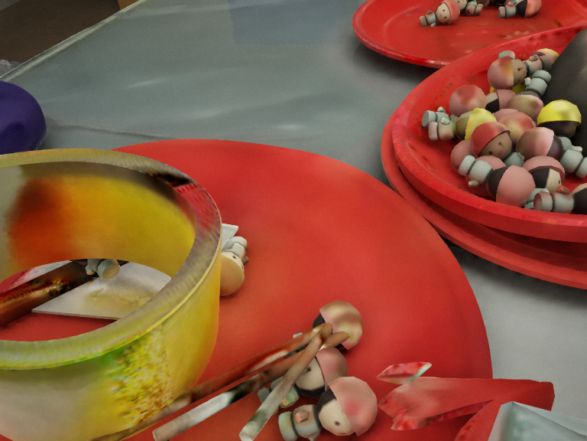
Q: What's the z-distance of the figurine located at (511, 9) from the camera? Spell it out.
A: Forty-two centimetres
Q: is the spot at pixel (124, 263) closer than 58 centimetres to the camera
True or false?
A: True
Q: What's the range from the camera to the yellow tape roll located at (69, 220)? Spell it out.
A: Nineteen centimetres
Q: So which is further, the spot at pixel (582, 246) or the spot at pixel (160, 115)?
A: The spot at pixel (160, 115)
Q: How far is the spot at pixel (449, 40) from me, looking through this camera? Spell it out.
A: Forty centimetres
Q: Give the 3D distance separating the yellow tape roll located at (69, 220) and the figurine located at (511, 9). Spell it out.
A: Thirty-nine centimetres
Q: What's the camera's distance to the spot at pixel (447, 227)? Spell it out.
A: Twenty-two centimetres
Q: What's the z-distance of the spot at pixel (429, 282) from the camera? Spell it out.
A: Twenty centimetres
